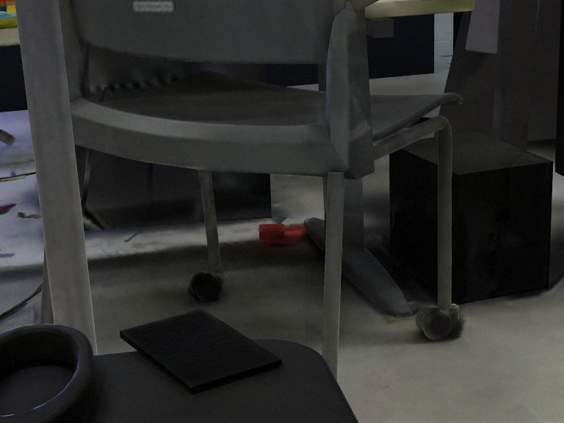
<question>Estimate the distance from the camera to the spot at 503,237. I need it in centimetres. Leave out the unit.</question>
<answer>213</answer>
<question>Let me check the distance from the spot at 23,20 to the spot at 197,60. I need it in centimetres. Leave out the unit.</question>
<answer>90</answer>
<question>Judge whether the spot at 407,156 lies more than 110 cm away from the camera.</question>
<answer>Yes</answer>
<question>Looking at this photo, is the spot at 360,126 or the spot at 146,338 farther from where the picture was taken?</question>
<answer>spot at 360,126</answer>
